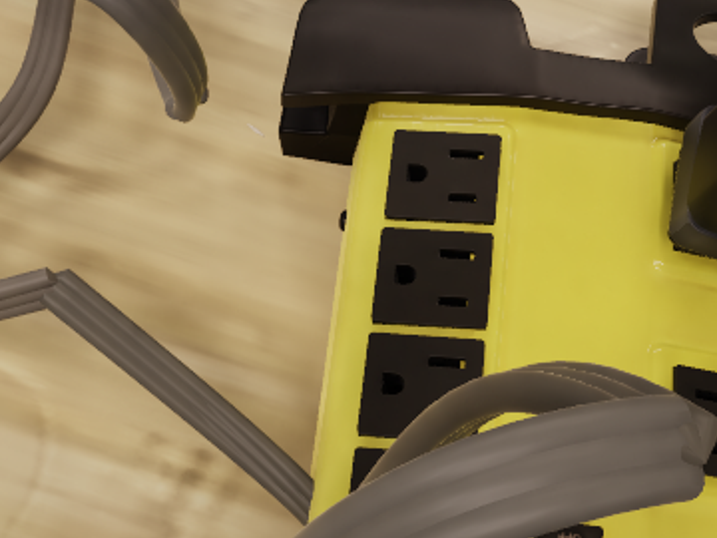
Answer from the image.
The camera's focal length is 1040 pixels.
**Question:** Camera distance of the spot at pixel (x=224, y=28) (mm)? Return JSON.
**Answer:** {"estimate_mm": 333}

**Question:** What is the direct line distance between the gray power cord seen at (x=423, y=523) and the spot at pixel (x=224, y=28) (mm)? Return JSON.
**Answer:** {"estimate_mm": 268}

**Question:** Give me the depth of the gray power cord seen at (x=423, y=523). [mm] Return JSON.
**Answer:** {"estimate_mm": 88}

